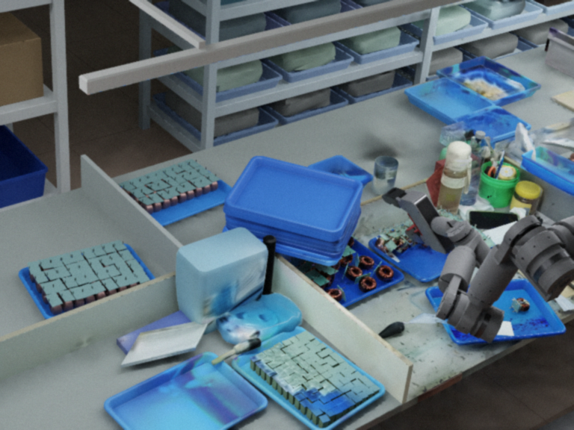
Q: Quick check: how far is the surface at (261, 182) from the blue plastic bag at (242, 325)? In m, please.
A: 0.45 m
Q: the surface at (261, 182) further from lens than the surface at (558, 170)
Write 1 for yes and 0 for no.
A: 0
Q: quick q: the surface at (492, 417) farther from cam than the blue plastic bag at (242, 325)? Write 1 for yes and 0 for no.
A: 1
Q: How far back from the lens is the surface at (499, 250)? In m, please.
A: 2.31 m
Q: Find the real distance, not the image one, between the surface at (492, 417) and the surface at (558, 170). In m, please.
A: 0.89 m
